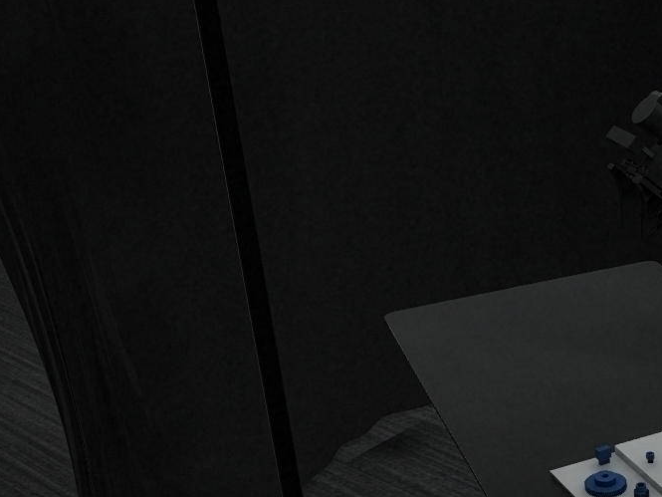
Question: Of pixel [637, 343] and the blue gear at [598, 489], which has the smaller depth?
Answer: The blue gear at [598, 489]

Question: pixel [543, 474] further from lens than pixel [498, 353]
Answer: No

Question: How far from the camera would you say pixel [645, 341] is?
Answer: 2.6 m

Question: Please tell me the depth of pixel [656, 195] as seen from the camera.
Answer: 2.4 m

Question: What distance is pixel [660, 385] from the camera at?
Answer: 2.4 m

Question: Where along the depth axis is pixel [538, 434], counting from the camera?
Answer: 2.3 m

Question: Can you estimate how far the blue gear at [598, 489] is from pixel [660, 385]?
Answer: 0.4 m

